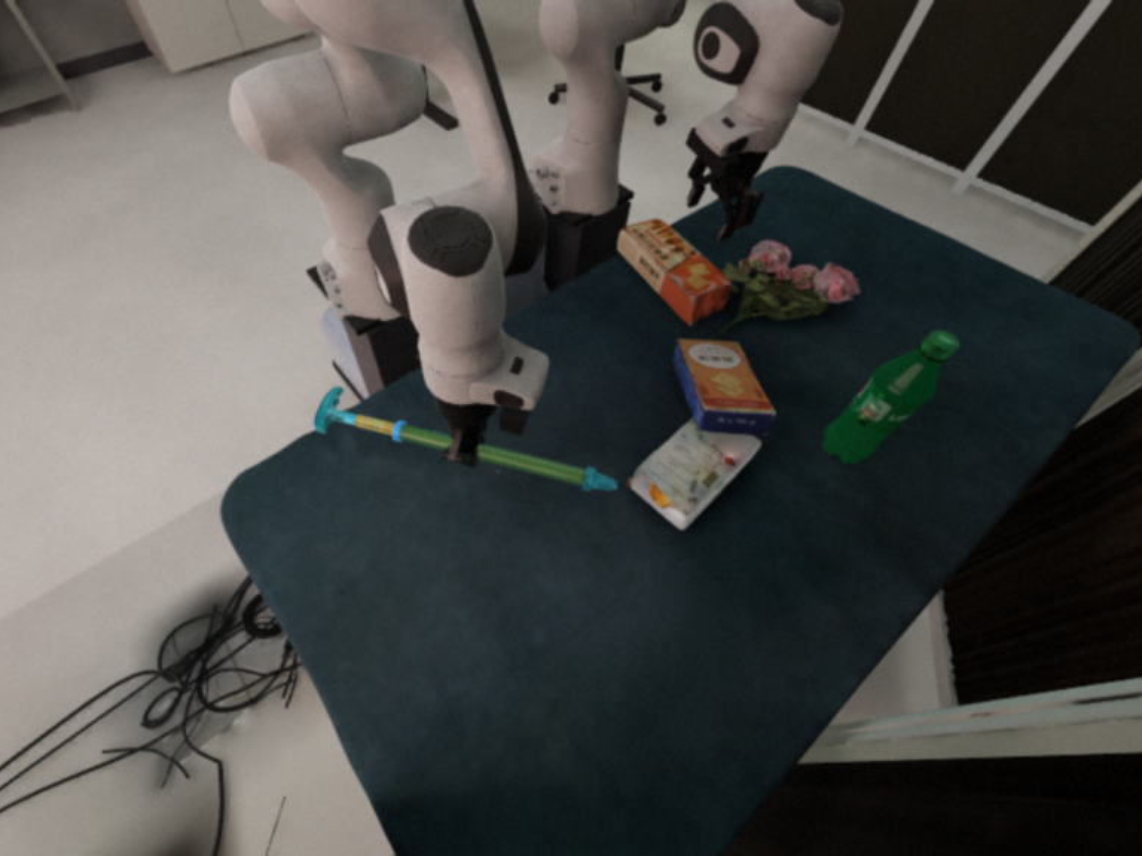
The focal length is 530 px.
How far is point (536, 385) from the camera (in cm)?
53.0
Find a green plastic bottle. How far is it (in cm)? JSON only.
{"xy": [863, 415], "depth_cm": 68.4}
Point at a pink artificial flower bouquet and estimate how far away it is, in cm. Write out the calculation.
Location: (770, 289)
Opposite edges: (767, 241), (785, 319)
Apparent size = √((785 − 767)² + (319 − 241)²) = 80 px
True size ≈ 14.5 cm
Distance = focal length × true size ÷ apparent size = 530 × 14.5 ÷ 80 = 96.1 cm
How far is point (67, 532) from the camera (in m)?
1.524
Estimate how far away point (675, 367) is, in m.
0.840
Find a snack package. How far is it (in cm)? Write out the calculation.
Location: (663, 263)
Opposite edges: (629, 224), (715, 310)
Apparent size = √((715 − 629)² + (310 − 224)²) = 122 px
True size ≈ 23.4 cm
Distance = focal length × true size ÷ apparent size = 530 × 23.4 ÷ 122 = 101.7 cm
